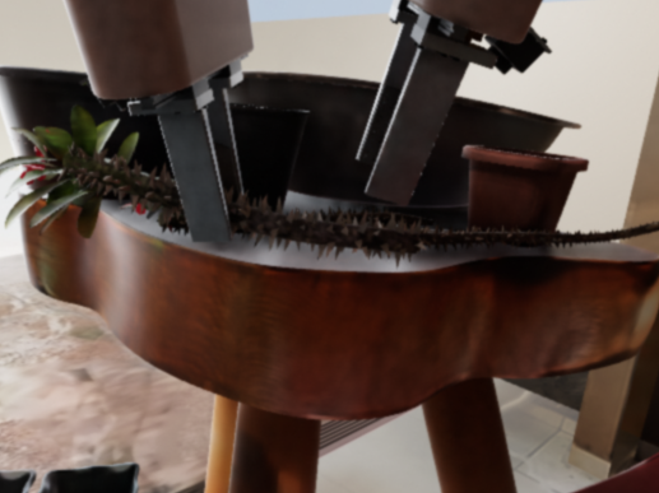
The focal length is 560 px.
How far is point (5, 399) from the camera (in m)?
1.75
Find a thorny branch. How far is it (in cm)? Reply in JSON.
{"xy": [100, 168], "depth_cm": 35.8}
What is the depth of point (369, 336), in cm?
50.5
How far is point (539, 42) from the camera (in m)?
0.30
